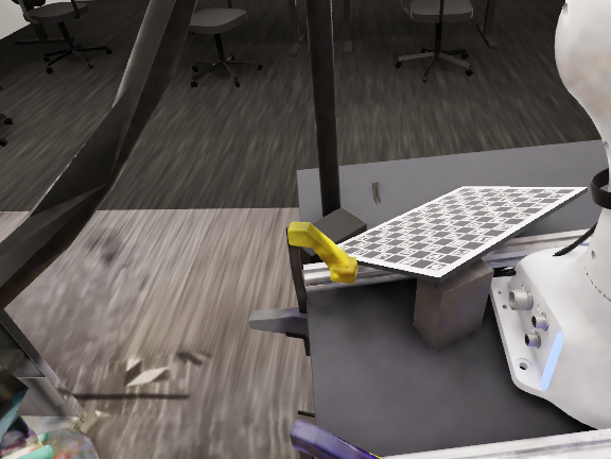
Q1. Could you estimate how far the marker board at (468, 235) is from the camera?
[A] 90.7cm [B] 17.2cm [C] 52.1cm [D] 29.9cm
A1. C

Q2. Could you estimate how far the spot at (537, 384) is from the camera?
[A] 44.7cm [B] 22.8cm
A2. A

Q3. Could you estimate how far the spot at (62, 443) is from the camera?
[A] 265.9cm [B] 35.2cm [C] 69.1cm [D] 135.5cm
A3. D

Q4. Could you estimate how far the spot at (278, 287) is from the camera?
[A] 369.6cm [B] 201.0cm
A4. B

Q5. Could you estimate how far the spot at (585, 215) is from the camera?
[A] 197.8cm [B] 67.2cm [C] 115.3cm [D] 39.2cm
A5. B

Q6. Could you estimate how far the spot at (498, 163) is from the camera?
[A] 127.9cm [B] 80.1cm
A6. B

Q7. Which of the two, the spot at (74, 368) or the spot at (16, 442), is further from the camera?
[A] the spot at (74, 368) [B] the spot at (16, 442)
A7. A

